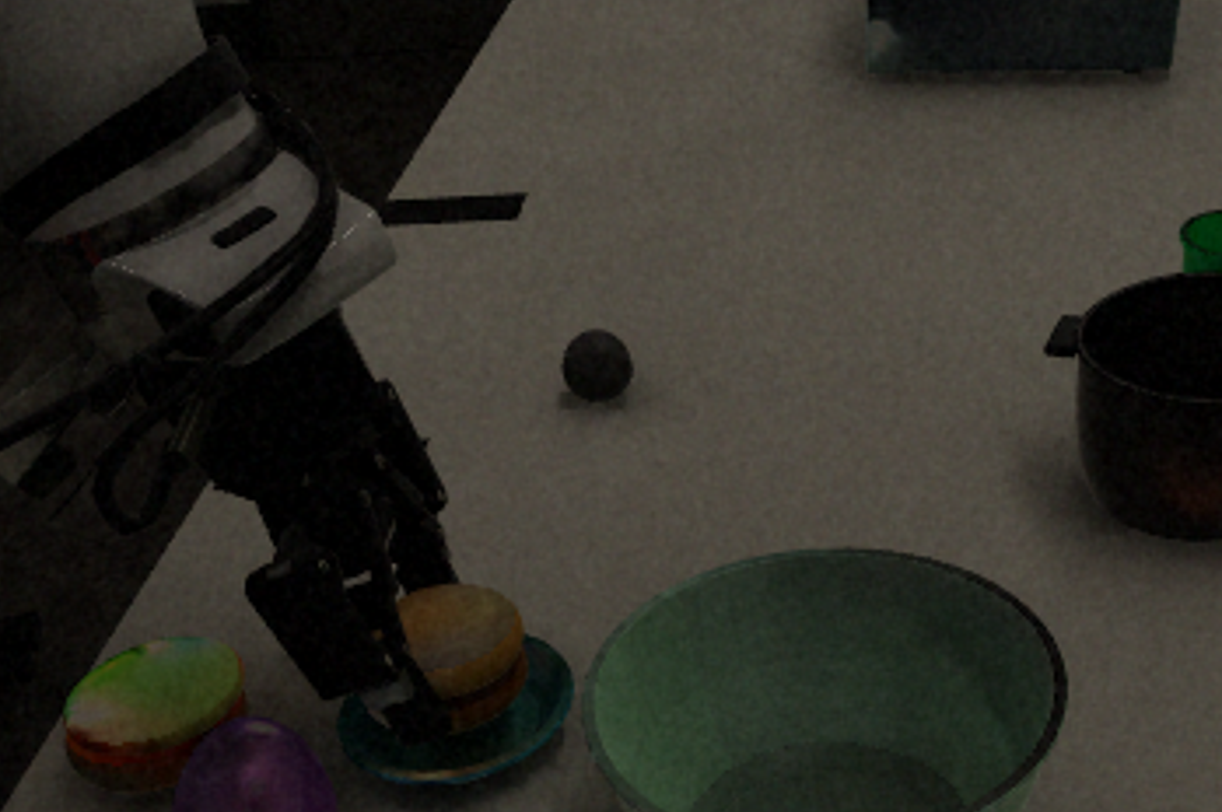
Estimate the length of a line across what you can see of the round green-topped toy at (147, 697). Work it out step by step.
Physical span ≈ 7.5 cm
Opposite edges: (63, 726), (244, 666)
Span in the image = √((244 - 63)² + (726 - 666)²) = 191 px
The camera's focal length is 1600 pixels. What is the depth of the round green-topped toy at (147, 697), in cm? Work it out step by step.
Depth = focal length · physical span / span in the image = 1600 · 7.5 / 191 = 62.8 cm
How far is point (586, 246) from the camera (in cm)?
107.5
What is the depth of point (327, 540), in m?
0.57
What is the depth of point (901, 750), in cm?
61.9
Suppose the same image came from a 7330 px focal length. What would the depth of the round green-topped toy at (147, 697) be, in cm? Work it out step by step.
Depth = focal length · physical span / span in the image = 7330 · 7.5 / 191 = 287.8 cm
